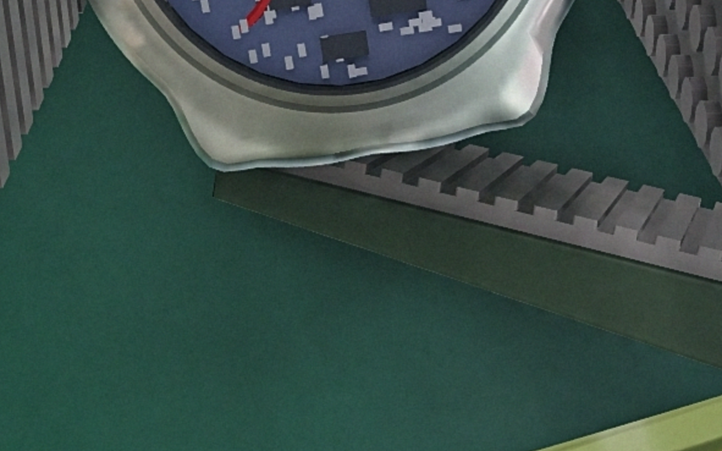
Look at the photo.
How far is the point at <598, 81> from where the picture was taken? Give it in meters. A rough figure will do. Number only.
0.18
How far away from the viewer does the point at <462, 241> sit? Give it in meters. A rough figure will do. Number only.
0.14
the depth at the point at <555, 212>? Give it in meters. A rough figure will do. Number only.
0.14
What's the range from the camera to the point at <244, 395>? Give it in meters. A rough figure will do. Number only.
0.19
